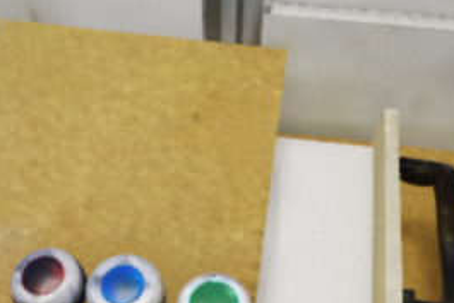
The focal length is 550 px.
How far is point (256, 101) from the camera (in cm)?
65.4
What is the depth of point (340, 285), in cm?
64.2
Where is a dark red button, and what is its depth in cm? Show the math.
Location: (45, 278)
Edge pixels: (27, 291), (57, 260)
Apparent size = √((57 - 27)² + (291 - 260)²) = 43 px
Physical size ≈ 3.8 cm
Distance = focal length · physical size / apparent size = 550 · 3.8 / 43 = 48.6 cm
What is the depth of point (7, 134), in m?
0.651
